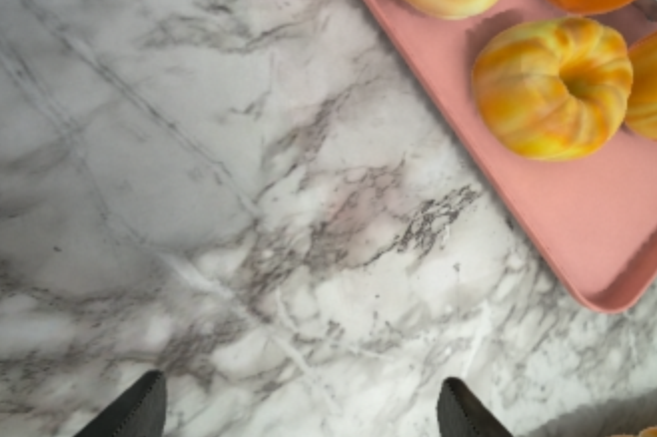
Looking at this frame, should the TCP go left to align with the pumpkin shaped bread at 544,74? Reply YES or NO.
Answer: NO
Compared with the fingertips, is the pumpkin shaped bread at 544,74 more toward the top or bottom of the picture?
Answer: top
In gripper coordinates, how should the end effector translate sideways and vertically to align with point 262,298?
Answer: 26 mm to the left, 34 mm down
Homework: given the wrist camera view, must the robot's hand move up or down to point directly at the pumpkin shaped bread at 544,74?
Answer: up
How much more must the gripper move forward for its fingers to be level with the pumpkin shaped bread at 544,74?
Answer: ~131 mm
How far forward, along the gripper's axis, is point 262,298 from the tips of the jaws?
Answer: ~75 mm
